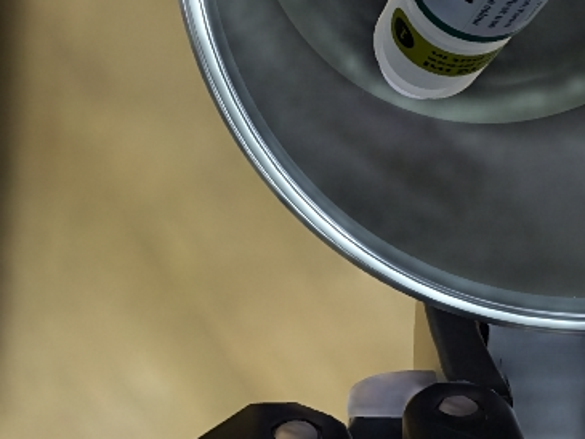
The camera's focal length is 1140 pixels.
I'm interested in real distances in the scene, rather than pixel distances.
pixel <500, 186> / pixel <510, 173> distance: 0.007 metres
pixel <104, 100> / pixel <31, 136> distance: 0.016 metres
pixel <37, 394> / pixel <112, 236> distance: 0.040 metres
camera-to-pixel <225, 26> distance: 0.120 metres
